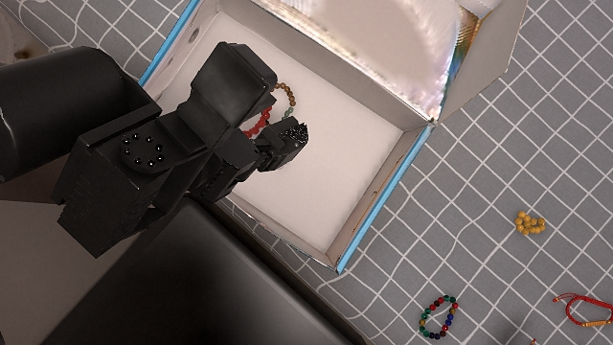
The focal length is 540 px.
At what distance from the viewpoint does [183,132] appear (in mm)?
398

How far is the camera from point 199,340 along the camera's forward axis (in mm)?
1107

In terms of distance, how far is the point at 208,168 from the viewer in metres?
0.455

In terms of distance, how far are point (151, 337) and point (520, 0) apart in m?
0.916

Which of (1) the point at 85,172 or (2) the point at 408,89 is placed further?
(2) the point at 408,89

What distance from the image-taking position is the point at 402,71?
0.735 m

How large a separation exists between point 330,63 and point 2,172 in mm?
473

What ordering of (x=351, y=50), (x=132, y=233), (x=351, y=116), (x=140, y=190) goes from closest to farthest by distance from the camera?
(x=140, y=190)
(x=132, y=233)
(x=351, y=50)
(x=351, y=116)

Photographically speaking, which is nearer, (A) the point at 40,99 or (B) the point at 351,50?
(A) the point at 40,99

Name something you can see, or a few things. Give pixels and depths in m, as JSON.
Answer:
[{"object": "red cord bracelet", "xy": [581, 298], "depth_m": 0.837}, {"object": "yellow bead bracelet", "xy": [532, 221], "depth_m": 0.829}, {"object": "multicolour bead bracelet", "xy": [448, 298], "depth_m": 0.824}]

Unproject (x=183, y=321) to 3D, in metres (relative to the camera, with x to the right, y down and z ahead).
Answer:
(-0.254, 0.307, 1.107)

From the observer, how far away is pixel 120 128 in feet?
1.287

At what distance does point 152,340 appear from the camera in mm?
1103

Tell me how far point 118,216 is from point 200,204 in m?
0.761

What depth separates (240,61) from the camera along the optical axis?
37.5cm

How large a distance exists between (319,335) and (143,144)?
32.94 inches

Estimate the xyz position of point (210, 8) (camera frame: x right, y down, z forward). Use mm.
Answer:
(-135, -230, 751)

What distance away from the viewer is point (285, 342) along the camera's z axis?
3.654 ft
